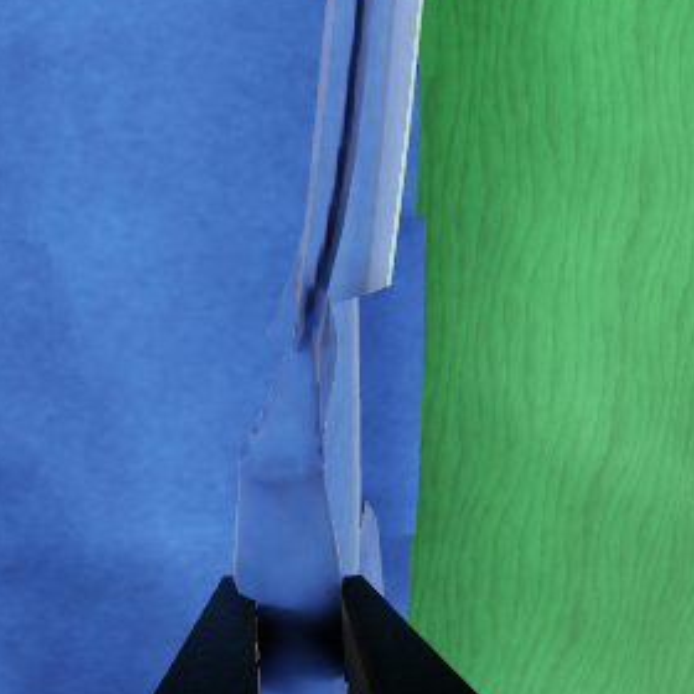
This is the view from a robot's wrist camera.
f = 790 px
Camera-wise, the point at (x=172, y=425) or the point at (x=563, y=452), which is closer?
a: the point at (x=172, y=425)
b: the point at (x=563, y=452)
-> a: the point at (x=172, y=425)
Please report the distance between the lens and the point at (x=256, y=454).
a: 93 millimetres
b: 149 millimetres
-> a: 93 millimetres
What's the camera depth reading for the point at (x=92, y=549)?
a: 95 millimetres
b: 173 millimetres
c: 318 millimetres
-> b: 173 millimetres
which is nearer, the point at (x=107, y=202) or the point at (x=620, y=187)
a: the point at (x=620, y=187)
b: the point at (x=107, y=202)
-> b: the point at (x=107, y=202)
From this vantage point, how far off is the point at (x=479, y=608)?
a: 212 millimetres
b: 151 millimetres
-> a: 212 millimetres
